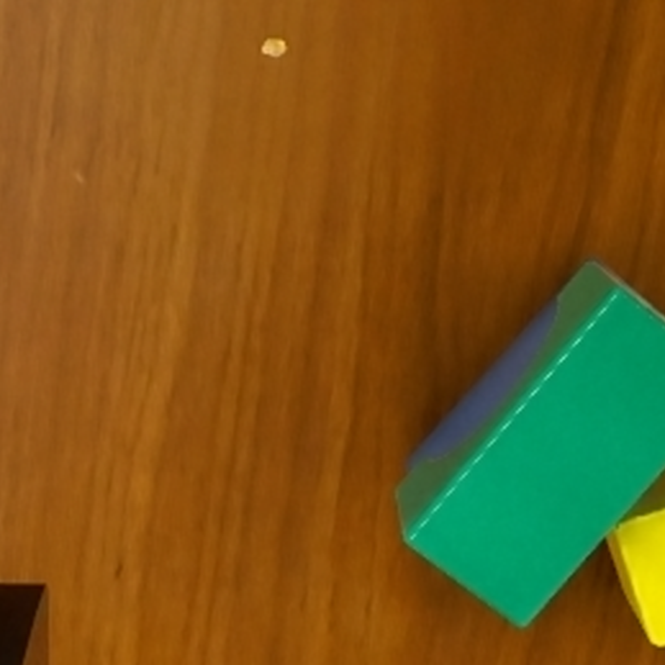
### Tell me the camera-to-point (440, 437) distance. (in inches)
13.6 inches

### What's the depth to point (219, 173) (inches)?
13.4 inches

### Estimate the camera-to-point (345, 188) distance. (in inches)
13.5 inches

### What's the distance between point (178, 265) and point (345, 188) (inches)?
1.5 inches

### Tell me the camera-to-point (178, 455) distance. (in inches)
13.9 inches

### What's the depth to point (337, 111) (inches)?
13.3 inches

